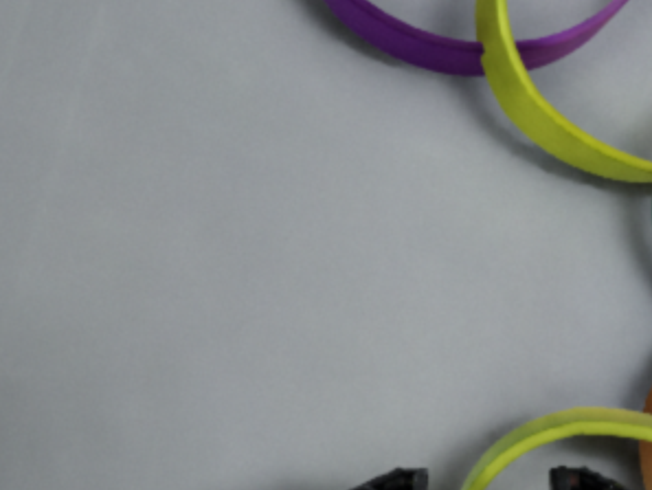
| the spot at (394,319) → the purple wristband @ (411,40) length | 4.9 centimetres. |
| distance from camera to the yellow wristband @ (637,422) | 14.9 centimetres. |
| the spot at (394,319) range from camera | 17.4 centimetres. |
| the purple wristband @ (411,40) depth value | 17.4 centimetres. |
